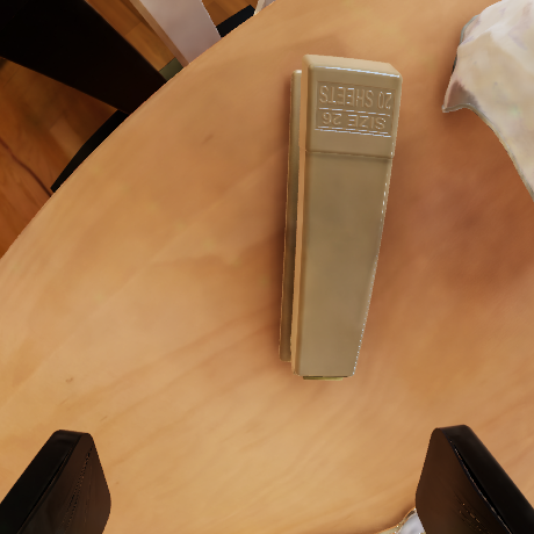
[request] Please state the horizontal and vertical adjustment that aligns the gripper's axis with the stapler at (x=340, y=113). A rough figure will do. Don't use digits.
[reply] Right: one inch and up: three inches
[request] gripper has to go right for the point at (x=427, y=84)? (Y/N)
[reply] Y
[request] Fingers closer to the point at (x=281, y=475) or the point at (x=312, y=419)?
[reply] The point at (x=312, y=419)
